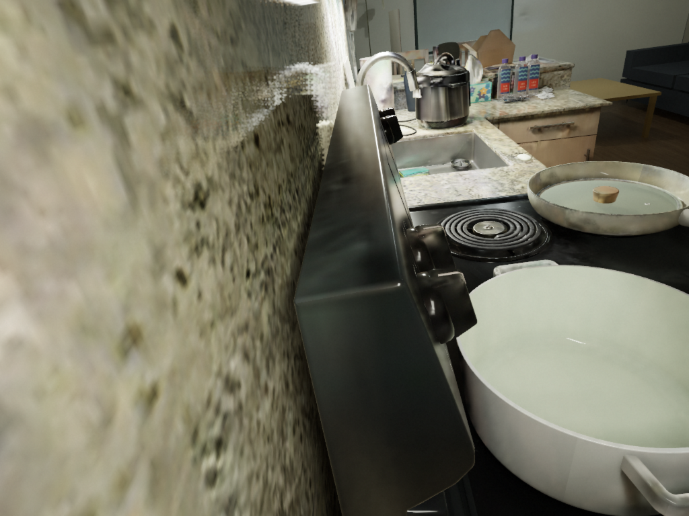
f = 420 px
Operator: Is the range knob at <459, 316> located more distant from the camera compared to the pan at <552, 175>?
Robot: No
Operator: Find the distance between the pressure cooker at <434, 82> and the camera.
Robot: 1.759 meters
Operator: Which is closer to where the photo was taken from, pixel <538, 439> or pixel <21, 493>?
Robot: Pixel <21, 493>
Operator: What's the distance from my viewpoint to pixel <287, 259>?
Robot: 0.360 meters
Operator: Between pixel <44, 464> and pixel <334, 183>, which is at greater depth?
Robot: Pixel <334, 183>
